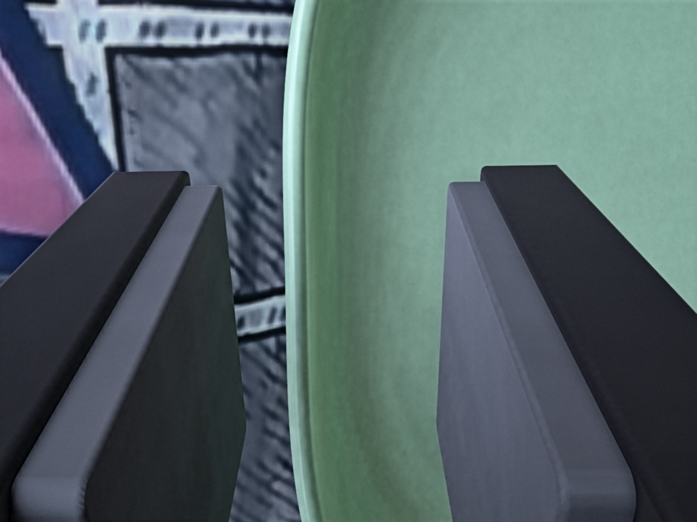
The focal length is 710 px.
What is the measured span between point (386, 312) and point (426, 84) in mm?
38

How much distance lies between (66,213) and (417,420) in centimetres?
6.5

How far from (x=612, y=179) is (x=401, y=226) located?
44mm

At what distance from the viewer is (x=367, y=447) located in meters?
0.116

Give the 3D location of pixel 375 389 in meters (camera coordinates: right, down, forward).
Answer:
(0.005, 0.021, 0.117)

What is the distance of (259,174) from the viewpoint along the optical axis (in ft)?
0.358

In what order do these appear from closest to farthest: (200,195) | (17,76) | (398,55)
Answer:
(200,195) < (17,76) < (398,55)

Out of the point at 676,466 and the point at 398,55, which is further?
the point at 398,55

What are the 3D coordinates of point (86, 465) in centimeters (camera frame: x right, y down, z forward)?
(-1.1, 0.9, 3.0)

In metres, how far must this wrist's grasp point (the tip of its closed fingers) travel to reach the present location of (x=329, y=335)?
0.042

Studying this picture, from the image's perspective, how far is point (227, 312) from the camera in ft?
0.203

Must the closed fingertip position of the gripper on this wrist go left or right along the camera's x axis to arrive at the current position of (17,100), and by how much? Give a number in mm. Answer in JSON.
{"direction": "left", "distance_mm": 42}

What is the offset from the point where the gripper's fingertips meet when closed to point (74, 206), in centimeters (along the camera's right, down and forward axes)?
(-3.7, -1.3, 3.1)

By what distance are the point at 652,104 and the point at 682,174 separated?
0.61 inches

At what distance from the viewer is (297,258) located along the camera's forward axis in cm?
8.4

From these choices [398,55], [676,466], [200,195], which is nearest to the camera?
[676,466]

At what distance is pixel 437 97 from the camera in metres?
0.117

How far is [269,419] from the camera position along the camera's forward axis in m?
0.114

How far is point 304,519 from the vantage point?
0.288ft

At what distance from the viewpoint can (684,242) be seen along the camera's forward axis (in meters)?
0.140

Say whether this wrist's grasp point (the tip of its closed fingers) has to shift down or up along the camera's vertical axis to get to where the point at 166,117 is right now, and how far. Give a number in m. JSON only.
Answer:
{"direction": "up", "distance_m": 0.026}

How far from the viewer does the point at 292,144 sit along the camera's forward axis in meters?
0.082

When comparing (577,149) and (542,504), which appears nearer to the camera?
(542,504)

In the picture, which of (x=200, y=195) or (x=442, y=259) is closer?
(x=200, y=195)

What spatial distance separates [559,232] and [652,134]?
100mm

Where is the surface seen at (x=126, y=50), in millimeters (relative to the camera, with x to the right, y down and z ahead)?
(-31, -29, 98)

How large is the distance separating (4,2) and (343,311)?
63mm
